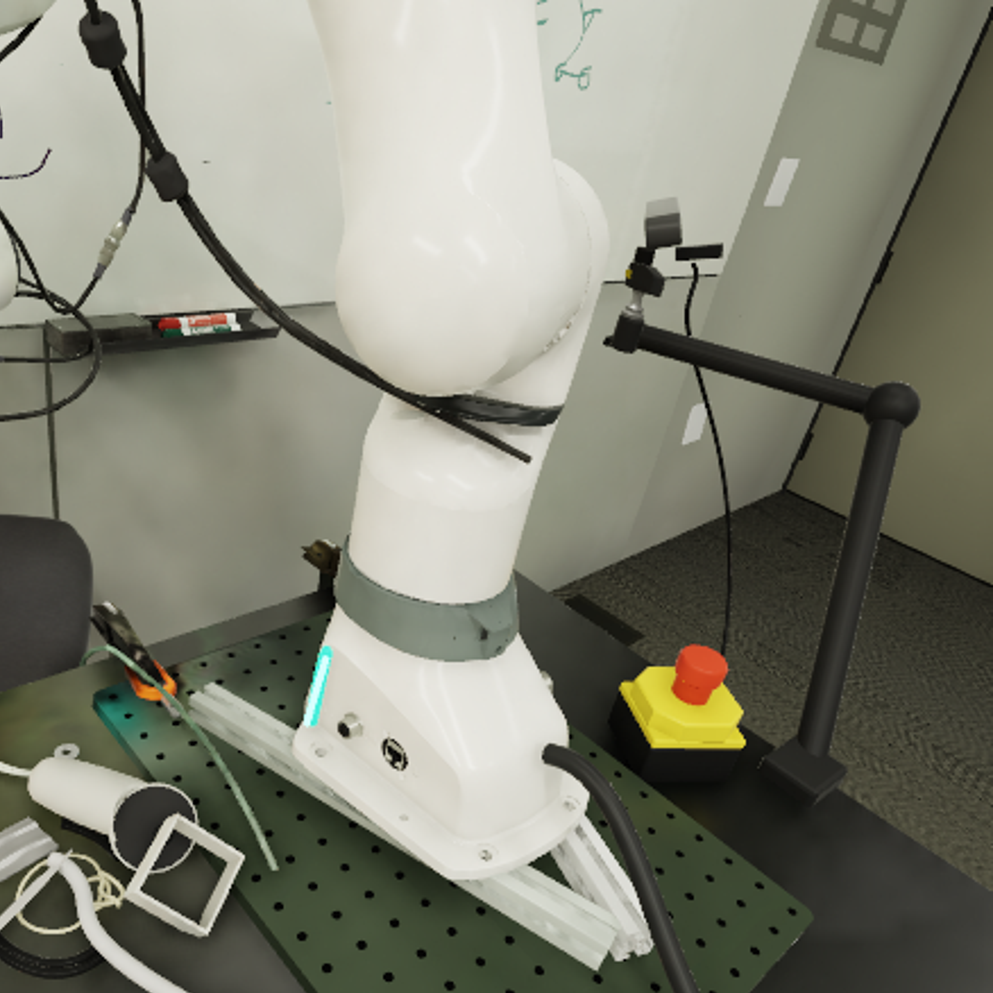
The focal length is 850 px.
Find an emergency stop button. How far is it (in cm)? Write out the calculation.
Pixel: (681, 744)
Endpoints: (652, 666), (713, 781)
Span in pixels = sqrt((713 - 652)^2 + (781 - 666)^2) = 130 px
Real span ≈ 10.3 cm
Depth = focal length * real span / span in pixels = 850 * 10.3 / 130 = 67.3 cm
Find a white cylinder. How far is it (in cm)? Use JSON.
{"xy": [87, 792], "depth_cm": 53.6}
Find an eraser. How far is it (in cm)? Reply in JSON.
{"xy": [98, 323], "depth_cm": 111.7}
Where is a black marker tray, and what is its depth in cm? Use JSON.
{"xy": [225, 336], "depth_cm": 122.8}
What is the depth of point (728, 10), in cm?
174.8
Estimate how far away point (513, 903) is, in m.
0.54
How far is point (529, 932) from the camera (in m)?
0.53
